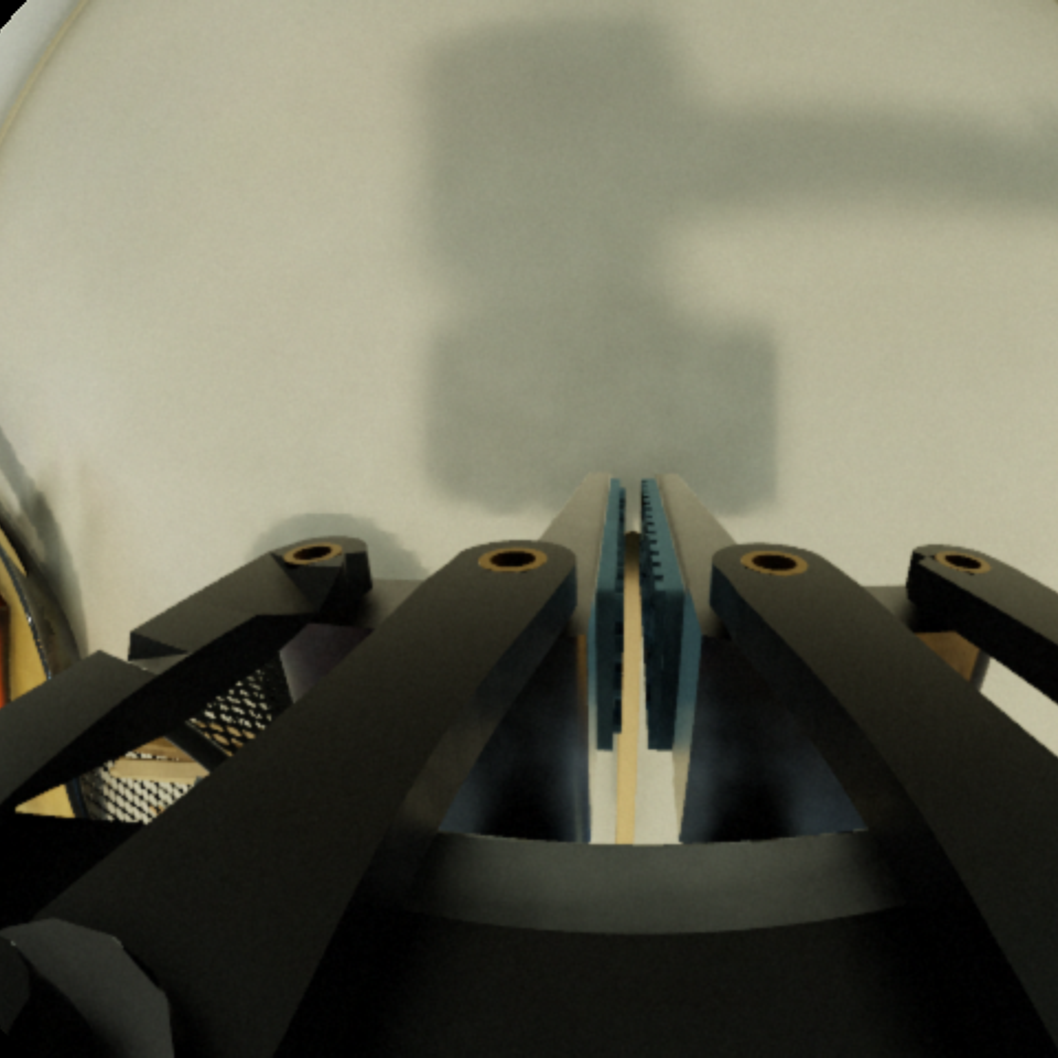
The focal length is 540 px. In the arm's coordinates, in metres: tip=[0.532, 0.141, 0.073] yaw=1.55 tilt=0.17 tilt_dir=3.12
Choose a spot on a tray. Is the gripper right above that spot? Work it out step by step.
Tray: pixel (36, 605)
Where the gripper would land: (630, 510)
Gap right in the image ≈ -0.274 m
Gap up in the image ≈ -0.044 m
Image right, in the arm's axes = (cos(yaw), sin(yaw)) = (cos(1.55), sin(1.55)) = (0.021, 1.000)
Image up, in the arm's axes = (-sin(yaw), cos(yaw)) = (-1.000, 0.021)
Move = gap right * image right + gap up * image up = -0.274 * (0.021, 1.000) + (-0.044) * (-1.000, 0.021) = (0.038, -0.275) m
New position = tip + move = (0.532, 0.141) + (0.038, -0.275) = (0.570, -0.134) m
Length of the move = sqrt(0.038^2 + (-0.275)^2) = 0.278 m
Lined up (within 0.02 m)? 0.278 >= 0.02, so no
